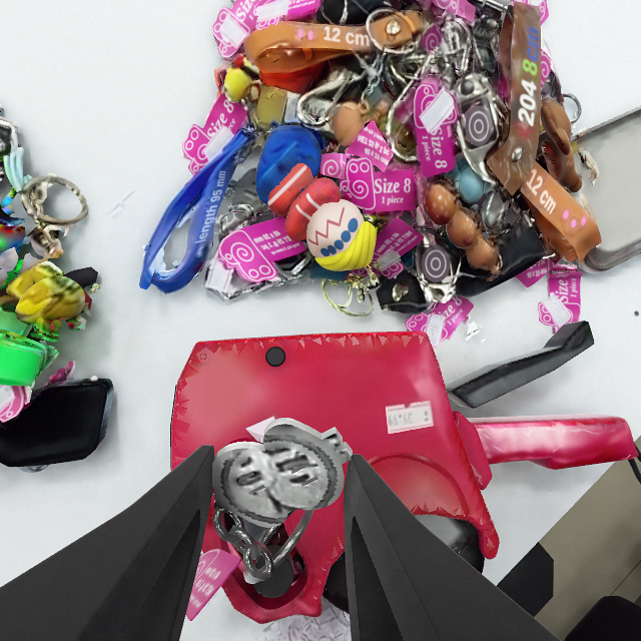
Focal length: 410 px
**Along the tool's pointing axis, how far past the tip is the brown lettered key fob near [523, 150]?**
Approximately 14.4 cm.

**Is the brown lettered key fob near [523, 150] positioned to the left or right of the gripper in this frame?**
Right.

